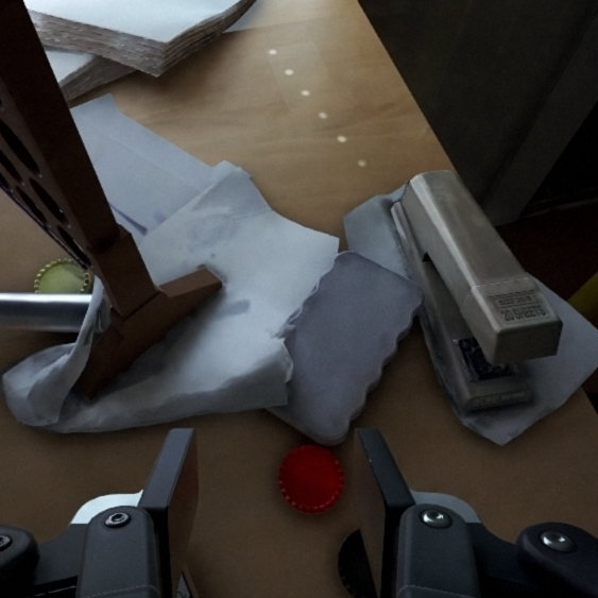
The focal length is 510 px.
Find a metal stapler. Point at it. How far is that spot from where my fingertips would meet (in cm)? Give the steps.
Where the fingertips would meet: pixel (275, 459), depth: about 13.7 cm
Metal stapler: pixel (454, 276), depth: about 26.4 cm
Ahead = object depth - fingertip depth = 26.4 - 13.7 = 12.7 cm
Right of the fingertips: about 9.4 cm
Down from the fingertips: about -5.7 cm
Straight-line distance = sqrt(ahead^2 + right^2 + down^2) = sqrt(12.7^2 + 9.4^2 + (-5.7)^2) = 16.8 cm
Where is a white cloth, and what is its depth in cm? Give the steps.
Position in the image: (202, 354)
Opposite edges: (73, 432), (325, 233)
Size in the image = sqrt((325 - 73)^2 + (432 - 233)^2) = 321 px
True size: about 18.3 cm
Distance from the camera = focal length * true size / size in the image = 510 * 18.3 / 321 = 29.1 cm
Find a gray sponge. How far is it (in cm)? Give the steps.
Position in the image: (351, 343)
Opposite edges: (292, 319), (382, 372)
Size in the image = sqrt((382 - 292)^2 + (372 - 319)^2) = 104 px
True size: about 5.6 cm
Distance from the camera = focal length * true size / size in the image = 510 * 5.6 / 104 = 27.5 cm
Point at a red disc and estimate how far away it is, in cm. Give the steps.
Position in the image: (307, 489)
Opposite edges: (311, 445), (311, 513)
Size in the image = 513 - 445 = 68 px
True size: about 3.2 cm
Distance from the camera = focal length * true size / size in the image = 510 * 3.2 / 68 = 24.0 cm
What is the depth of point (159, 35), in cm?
37.0
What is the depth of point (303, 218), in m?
0.336
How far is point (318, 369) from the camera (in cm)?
26.6
